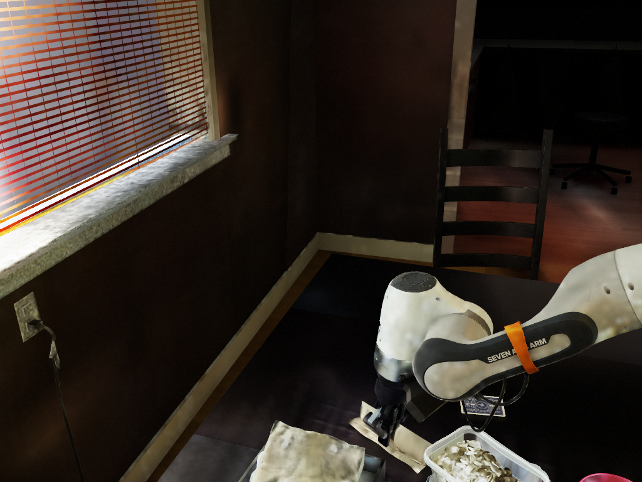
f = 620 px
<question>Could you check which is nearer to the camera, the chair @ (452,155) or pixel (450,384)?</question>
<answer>pixel (450,384)</answer>
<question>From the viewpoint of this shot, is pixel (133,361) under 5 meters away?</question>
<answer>yes</answer>
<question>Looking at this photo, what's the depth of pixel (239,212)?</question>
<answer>2.62 meters</answer>
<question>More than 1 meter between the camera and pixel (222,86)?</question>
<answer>yes</answer>
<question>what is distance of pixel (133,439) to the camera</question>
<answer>2.00 meters</answer>
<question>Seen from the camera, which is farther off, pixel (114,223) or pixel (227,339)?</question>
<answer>pixel (227,339)</answer>
